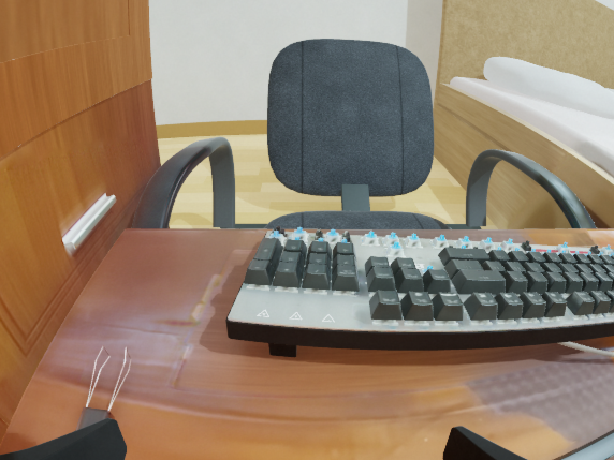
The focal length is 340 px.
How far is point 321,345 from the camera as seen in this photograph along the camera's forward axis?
0.634 feet

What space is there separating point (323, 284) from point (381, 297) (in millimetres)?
42

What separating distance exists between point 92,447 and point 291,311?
146 mm

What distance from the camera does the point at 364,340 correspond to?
0.621 feet

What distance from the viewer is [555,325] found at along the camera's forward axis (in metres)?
0.18

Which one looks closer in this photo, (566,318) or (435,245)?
(566,318)

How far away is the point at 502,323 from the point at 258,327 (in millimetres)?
153

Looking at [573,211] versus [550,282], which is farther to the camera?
[573,211]

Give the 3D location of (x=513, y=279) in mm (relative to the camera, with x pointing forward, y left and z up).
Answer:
(206, -144, -35)

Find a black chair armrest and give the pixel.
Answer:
(472, 217)

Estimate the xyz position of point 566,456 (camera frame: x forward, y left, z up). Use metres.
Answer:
(0.126, -0.153, -0.134)

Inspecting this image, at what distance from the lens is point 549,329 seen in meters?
0.18

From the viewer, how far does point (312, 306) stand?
208 mm

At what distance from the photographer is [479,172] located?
74.3cm

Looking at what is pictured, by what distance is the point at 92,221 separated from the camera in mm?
338

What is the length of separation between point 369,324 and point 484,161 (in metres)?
0.68

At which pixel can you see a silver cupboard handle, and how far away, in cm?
(76, 239), 30.6 cm

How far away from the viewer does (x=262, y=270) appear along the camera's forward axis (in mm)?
216
